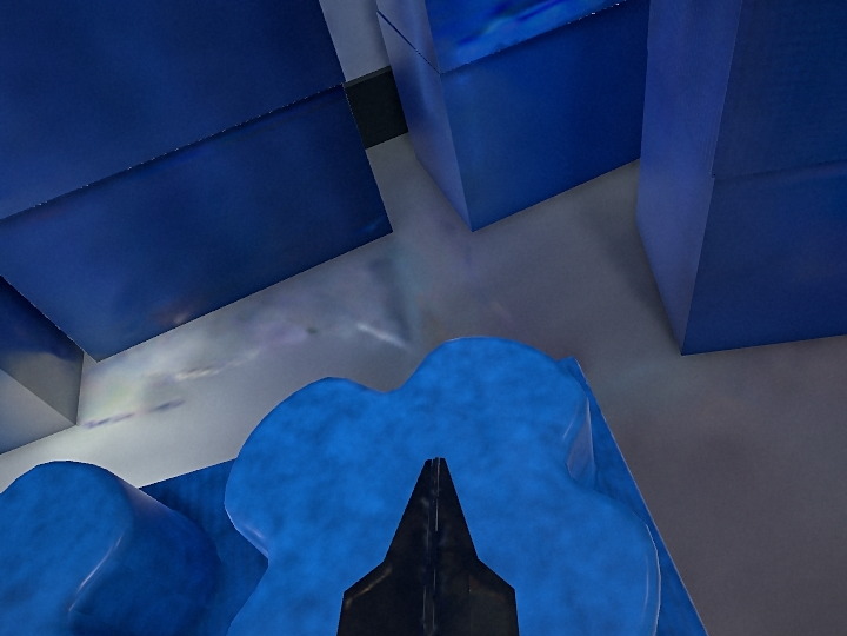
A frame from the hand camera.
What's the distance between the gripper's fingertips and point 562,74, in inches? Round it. 17
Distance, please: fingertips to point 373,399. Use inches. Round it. 3
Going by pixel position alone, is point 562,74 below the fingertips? no
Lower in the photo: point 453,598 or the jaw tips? point 453,598
